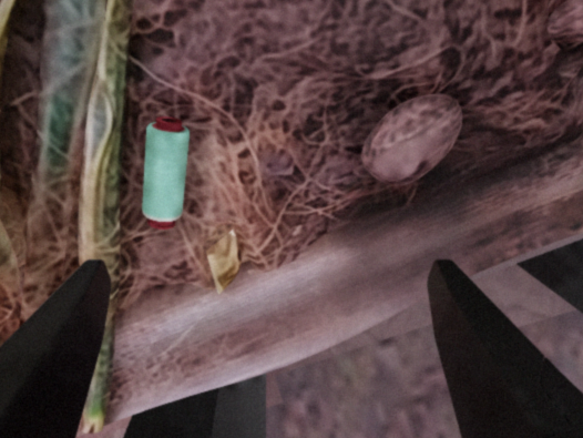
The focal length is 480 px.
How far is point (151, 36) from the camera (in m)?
0.211
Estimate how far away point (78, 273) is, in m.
0.118
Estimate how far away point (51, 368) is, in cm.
10.0
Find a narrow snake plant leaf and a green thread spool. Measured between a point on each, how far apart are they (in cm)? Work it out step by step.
Narrow snake plant leaf: at (114, 42), depth ≈ 20.9 cm
Green thread spool: at (159, 146), depth ≈ 21.9 cm
Difference in the image plane ≈ 4.7 cm
Depth difference = 21.9 - 20.9 = 1.0 cm
Distance = √(difference in the image plane² + depth difference²) = √(4.7² + 1.0²) = 4.8 cm
